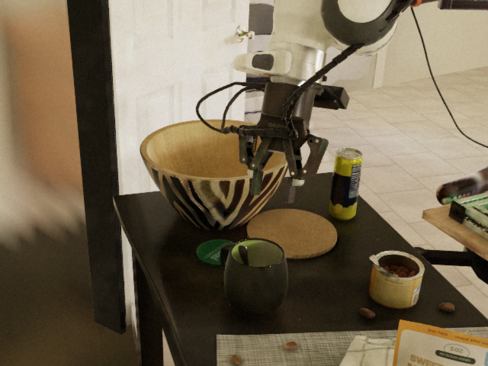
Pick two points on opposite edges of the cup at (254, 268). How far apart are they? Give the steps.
Actual span ≈ 12.9 cm
Edge pixels: (250, 237), (261, 317)
Apparent span = √((261 − 250)² + (317 − 237)²) = 81 px
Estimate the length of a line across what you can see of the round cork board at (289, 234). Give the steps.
Actual span ≈ 18.2 cm
Edge pixels: (246, 234), (336, 234)
Apparent span = 336 − 246 = 90 px
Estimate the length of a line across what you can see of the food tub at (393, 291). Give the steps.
Actual span ≈ 10.5 cm
Edge pixels: (396, 251), (396, 309)
Apparent span = 309 − 251 = 58 px
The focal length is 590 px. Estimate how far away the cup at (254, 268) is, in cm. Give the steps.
Distance from the camera = focal length × actual span ÷ apparent span = 590 × 12.9 ÷ 81 = 94.0 cm
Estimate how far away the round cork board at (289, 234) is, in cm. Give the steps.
Distance from the camera = focal length × actual span ÷ apparent span = 590 × 18.2 ÷ 90 = 119.3 cm
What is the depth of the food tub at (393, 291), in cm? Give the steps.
Distance from the camera = focal length × actual span ÷ apparent span = 590 × 10.5 ÷ 58 = 106.8 cm
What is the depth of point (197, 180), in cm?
106.7
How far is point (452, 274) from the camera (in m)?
2.384
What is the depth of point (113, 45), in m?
1.594
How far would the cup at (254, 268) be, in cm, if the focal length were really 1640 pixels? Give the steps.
Distance from the camera = focal length × actual span ÷ apparent span = 1640 × 12.9 ÷ 81 = 261.2 cm
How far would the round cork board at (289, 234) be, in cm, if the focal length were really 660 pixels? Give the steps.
Distance from the camera = focal length × actual span ÷ apparent span = 660 × 18.2 ÷ 90 = 133.5 cm
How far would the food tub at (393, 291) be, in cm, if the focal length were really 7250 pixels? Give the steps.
Distance from the camera = focal length × actual span ÷ apparent span = 7250 × 10.5 ÷ 58 = 1312.5 cm
